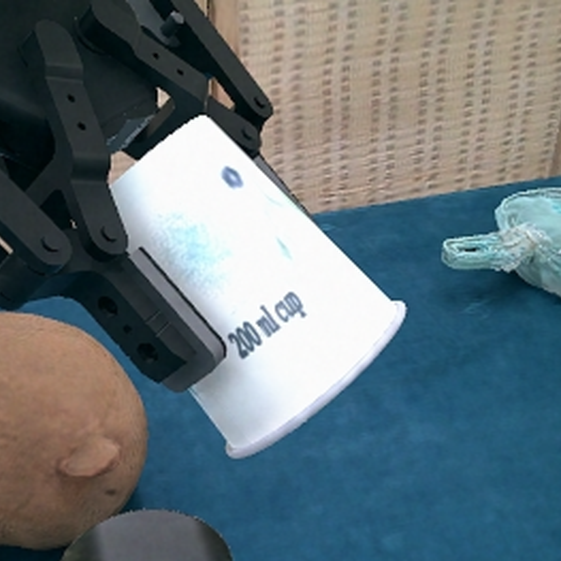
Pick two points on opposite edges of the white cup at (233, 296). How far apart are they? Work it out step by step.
Actual size: about 8.2 cm
Endpoints: (117, 180), (334, 397)
Apparent size = sqrt((334 - 117)^2 + (397 - 180)^2) = 307 px
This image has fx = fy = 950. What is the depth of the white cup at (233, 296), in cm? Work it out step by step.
Depth = focal length * actual size / apparent size = 950 * 8.2 / 307 = 25.4 cm
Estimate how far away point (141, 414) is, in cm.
47.3
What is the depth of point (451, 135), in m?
1.145
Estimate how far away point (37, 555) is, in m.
0.483
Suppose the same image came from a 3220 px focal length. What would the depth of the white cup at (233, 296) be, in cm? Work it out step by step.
Depth = focal length * actual size / apparent size = 3220 * 8.2 / 307 = 86.0 cm
